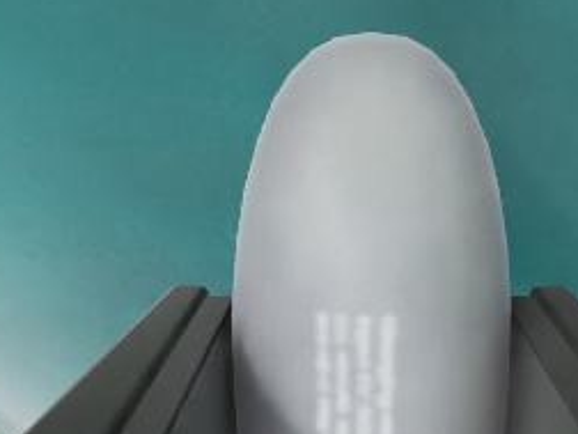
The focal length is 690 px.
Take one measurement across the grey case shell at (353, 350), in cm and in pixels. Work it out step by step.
Physical size: about 2.5 cm
Edge pixels: (232, 350), (508, 350)
Size in pixels = 508 - 232 = 276 px
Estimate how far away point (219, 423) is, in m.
0.06
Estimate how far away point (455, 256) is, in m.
0.05
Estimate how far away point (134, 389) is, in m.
0.05
